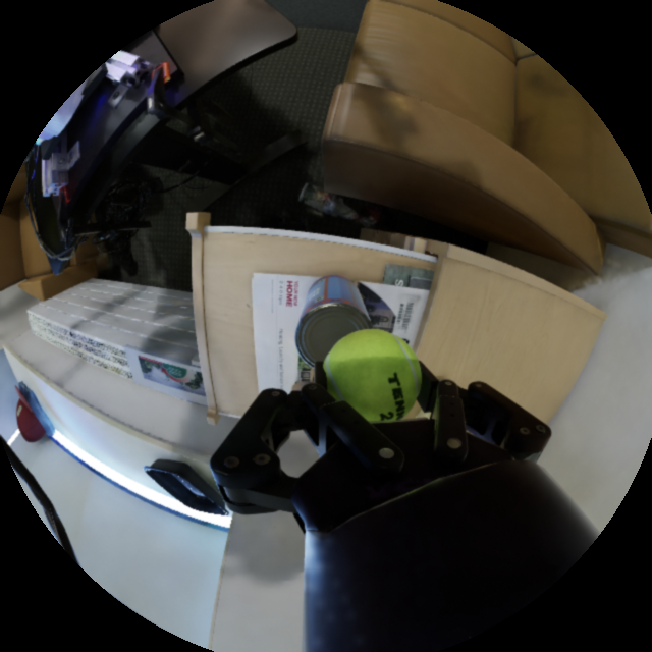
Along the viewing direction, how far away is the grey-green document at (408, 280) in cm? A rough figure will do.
31 centimetres.
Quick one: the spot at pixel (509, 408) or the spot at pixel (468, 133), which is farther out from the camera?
The spot at pixel (468, 133).
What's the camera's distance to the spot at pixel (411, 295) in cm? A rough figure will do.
31 centimetres.
